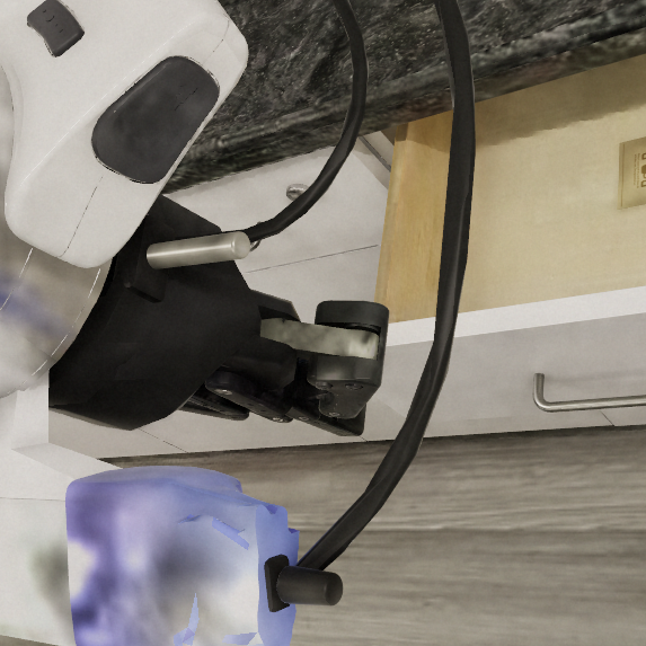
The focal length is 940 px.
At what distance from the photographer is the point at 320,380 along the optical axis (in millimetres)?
301

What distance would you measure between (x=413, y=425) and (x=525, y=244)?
63.8 cm

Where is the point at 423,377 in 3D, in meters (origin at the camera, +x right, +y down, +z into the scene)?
(0.019, 0.011, 0.182)

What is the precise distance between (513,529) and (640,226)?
824 millimetres

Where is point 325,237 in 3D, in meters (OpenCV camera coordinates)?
(0.002, -0.085, 0.961)

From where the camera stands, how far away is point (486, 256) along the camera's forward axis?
813 mm

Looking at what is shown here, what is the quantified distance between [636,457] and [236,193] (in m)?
0.810

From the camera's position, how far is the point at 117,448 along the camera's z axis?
1807mm

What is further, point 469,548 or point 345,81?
point 469,548

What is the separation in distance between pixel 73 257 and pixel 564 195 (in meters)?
0.636

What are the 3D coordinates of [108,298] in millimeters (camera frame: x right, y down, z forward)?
(-57, -7, 249)

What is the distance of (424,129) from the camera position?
33.07 inches

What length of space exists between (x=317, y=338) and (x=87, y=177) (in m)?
0.106

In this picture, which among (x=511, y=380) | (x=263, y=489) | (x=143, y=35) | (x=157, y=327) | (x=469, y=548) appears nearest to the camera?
(x=143, y=35)

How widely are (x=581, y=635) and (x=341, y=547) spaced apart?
1275 mm

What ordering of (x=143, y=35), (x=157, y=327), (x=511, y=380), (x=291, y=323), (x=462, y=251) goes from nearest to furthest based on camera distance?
(x=462, y=251), (x=143, y=35), (x=157, y=327), (x=291, y=323), (x=511, y=380)

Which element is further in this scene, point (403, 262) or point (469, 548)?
point (469, 548)

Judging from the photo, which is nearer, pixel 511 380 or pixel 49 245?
pixel 49 245

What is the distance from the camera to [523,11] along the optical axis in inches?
27.19

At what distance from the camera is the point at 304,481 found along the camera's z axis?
5.665 feet

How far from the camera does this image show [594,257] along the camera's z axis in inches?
29.73

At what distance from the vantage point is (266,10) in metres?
0.868

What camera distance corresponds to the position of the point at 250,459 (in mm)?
1822
